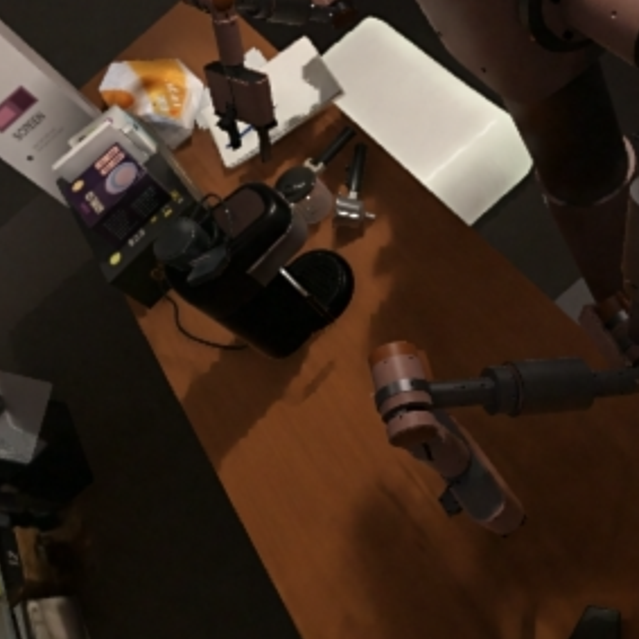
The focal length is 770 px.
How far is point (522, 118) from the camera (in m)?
1.194
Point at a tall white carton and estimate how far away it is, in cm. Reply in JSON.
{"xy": [5, 93], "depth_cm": 159.7}
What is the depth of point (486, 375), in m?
0.834
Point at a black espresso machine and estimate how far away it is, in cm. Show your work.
Pixel: (283, 231)
Edge pixels: (217, 322), (306, 232)
Size in the image = √((306 - 217)² + (322 - 232)²) = 127 px
Actual size ≈ 20.5 cm
Distance from the camera = focal length × actual size / size in the image = 770 × 20.5 / 127 = 124.3 cm
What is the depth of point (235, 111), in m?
1.369
